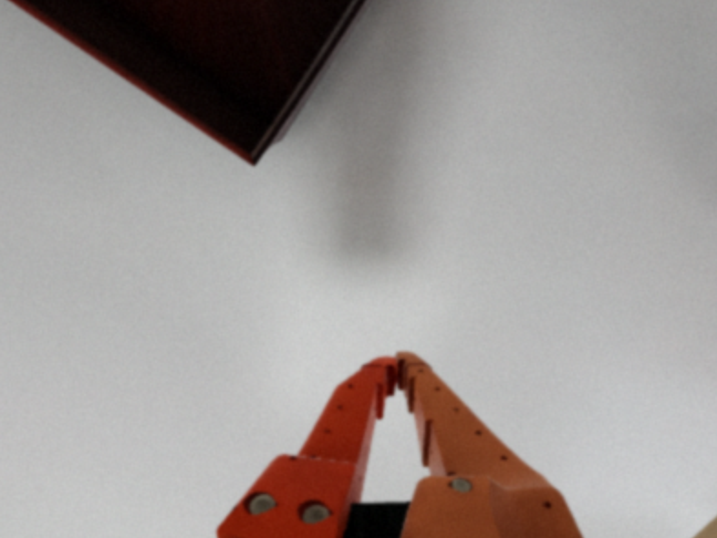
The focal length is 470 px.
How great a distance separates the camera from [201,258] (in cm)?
20.5

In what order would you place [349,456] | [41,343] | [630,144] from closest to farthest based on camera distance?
[349,456], [630,144], [41,343]

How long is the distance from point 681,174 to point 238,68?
18.2cm

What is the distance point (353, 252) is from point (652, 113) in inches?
5.08

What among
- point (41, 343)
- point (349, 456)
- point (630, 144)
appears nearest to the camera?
point (349, 456)

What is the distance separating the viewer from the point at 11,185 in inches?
7.38

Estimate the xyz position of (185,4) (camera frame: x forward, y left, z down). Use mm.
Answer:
(163, 59, -90)

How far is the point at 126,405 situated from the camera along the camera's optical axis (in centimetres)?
23.9

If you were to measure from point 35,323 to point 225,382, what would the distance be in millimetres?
92

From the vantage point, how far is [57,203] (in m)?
0.19

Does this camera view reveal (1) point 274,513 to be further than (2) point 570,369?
No

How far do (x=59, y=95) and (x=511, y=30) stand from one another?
0.548ft

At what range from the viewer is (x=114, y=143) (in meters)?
0.18

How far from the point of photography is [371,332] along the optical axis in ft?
0.74

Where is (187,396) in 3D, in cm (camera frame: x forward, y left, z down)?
(23.8, 8.9, 6.6)

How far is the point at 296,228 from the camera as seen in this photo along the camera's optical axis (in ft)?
0.66

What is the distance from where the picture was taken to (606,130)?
0.625 feet

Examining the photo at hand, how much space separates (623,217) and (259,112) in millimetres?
158

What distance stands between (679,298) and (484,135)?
0.13m

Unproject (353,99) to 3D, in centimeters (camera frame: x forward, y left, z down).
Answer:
(18.0, 0.2, -6.4)

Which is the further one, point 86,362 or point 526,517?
point 86,362

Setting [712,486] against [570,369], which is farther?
[712,486]

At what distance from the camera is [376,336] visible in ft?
0.75
